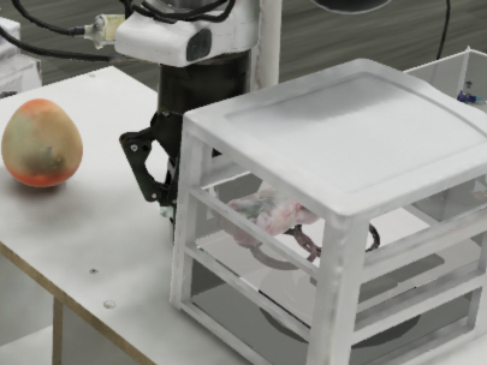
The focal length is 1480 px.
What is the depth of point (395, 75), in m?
1.203
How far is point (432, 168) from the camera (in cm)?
107.1
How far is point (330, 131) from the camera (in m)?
1.118
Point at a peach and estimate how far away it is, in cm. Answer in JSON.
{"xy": [49, 154], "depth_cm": 132.1}
